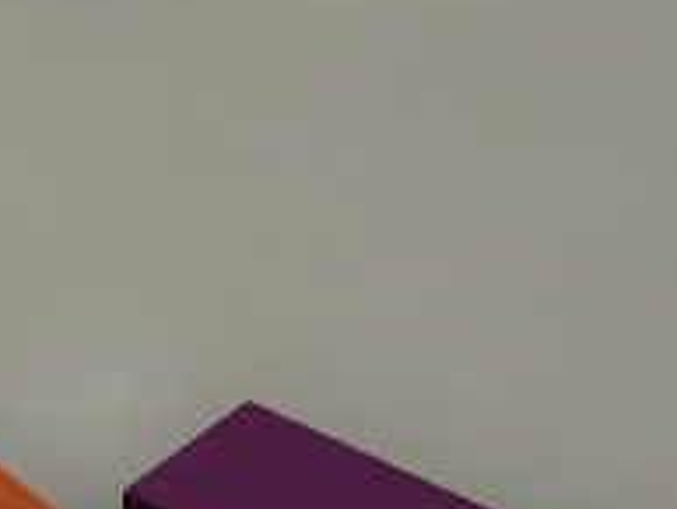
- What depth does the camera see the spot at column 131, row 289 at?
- 797 millimeters.
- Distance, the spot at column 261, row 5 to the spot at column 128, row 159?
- 50 millimeters.
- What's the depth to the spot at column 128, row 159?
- 826 millimeters.
